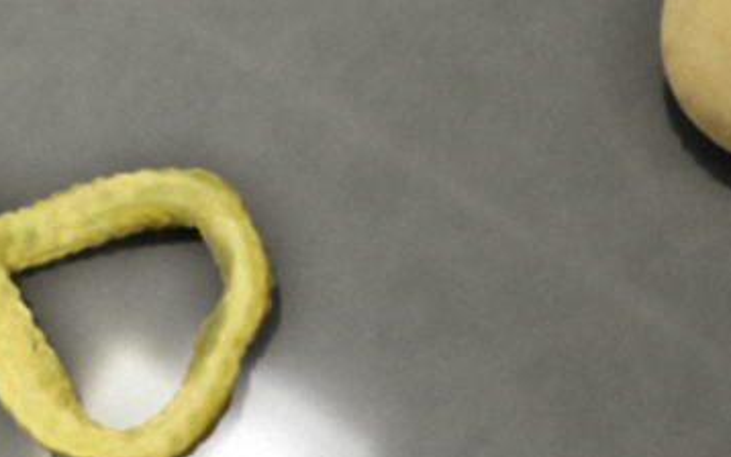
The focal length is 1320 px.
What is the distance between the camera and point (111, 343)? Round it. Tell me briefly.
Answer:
Point (111, 343) appears at a camera distance of 0.27 m.
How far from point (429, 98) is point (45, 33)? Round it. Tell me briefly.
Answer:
The distance from point (45, 33) to point (429, 98) is 0.09 m.
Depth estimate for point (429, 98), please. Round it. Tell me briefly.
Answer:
From where the picture was taken, point (429, 98) is about 0.28 m away.
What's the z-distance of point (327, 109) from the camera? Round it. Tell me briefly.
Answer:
Point (327, 109) is at a depth of 0.28 m.
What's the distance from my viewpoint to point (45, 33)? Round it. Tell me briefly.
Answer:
Along the camera's viewing axis, point (45, 33) is 0.29 m out.
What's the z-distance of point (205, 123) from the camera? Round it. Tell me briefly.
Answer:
The depth of point (205, 123) is 0.28 m.
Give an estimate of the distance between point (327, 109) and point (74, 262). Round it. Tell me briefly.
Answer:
The segment joining point (327, 109) and point (74, 262) has a length of 0.06 m.
